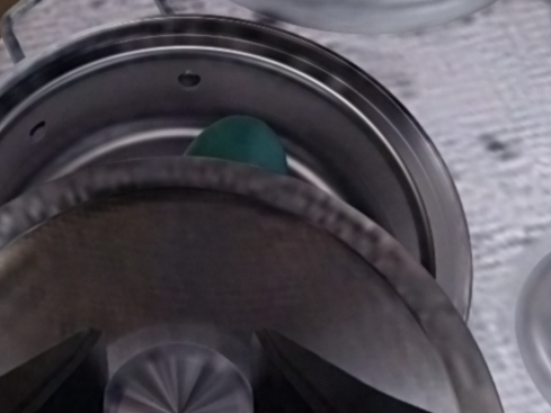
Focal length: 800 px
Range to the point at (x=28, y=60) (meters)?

0.158

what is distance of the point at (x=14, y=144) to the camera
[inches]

6.4

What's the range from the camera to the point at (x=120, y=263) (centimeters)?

12.2

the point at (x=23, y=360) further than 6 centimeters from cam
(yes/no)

yes

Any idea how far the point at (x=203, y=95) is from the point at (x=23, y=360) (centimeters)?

8.8

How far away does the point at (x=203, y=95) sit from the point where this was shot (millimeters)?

184

